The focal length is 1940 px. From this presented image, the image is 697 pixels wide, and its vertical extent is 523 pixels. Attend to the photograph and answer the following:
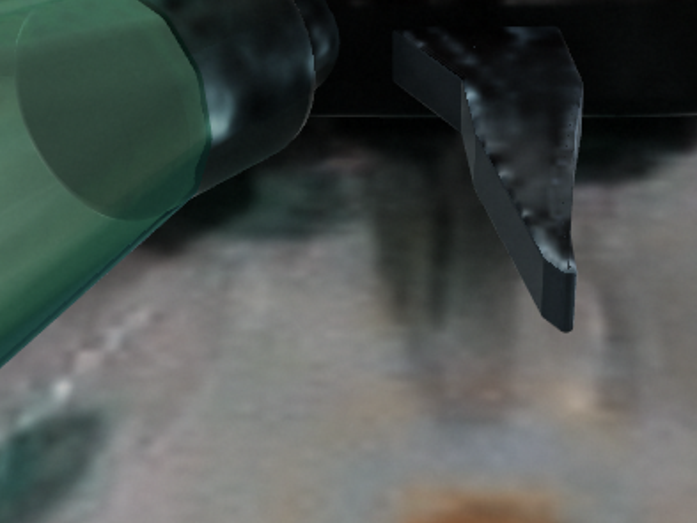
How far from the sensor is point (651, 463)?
0.218 m

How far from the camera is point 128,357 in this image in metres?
0.235

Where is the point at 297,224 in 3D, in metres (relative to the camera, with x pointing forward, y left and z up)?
(0.259, 0.007, 0.005)

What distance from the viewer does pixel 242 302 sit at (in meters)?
0.244

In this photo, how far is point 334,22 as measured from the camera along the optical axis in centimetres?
26.3

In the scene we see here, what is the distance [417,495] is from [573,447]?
1.9cm

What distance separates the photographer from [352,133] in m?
0.278

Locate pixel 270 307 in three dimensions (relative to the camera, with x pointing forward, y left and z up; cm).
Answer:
(24.3, 1.0, -0.6)

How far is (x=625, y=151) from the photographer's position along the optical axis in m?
0.272

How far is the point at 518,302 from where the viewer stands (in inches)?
9.59

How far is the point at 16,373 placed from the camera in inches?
9.17

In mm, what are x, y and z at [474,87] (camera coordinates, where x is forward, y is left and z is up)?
(250, -16, 22)

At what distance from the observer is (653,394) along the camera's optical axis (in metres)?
0.228
